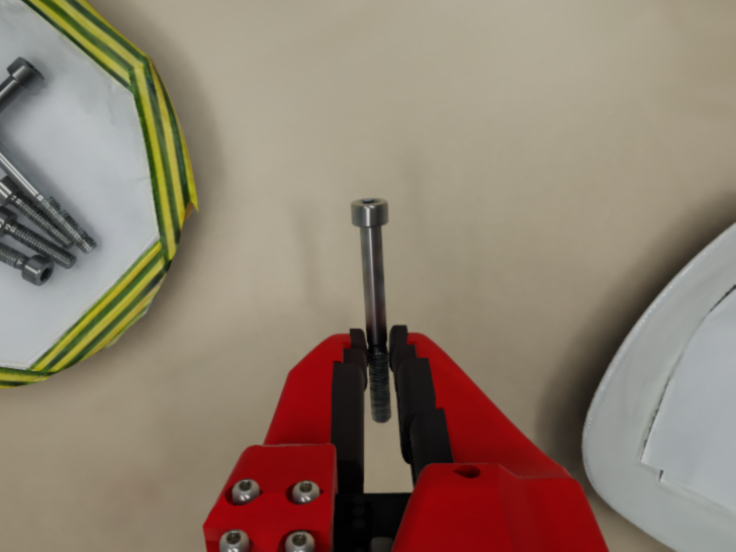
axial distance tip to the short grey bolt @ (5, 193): 1.8 in
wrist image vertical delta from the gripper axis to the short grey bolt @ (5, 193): 1.0 in up
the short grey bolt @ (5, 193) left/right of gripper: Left
